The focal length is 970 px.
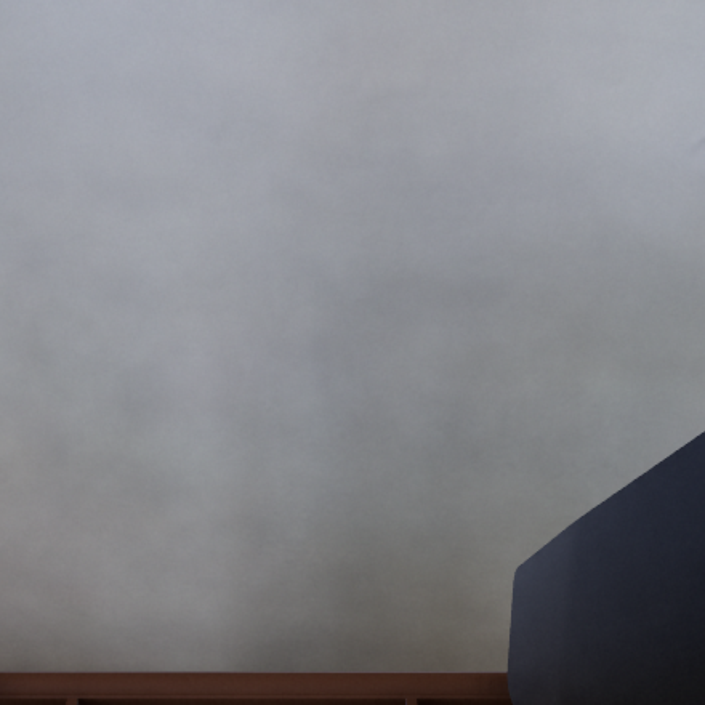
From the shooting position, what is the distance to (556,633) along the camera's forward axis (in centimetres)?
7.3

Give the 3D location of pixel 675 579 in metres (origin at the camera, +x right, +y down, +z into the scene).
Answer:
(0.017, 0.012, 0.054)

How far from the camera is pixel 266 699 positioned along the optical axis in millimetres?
101

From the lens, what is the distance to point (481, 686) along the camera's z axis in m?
0.10

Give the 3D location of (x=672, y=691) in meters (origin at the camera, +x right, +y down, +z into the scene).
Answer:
(0.017, 0.018, 0.055)

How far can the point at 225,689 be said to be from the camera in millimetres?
101

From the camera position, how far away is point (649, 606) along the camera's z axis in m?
0.06

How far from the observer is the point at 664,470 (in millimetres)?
55

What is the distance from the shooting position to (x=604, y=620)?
0.210 feet

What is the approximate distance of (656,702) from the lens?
5.7cm

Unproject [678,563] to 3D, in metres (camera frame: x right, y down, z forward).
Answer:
(0.017, 0.011, 0.054)

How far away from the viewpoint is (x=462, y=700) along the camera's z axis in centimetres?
10.3
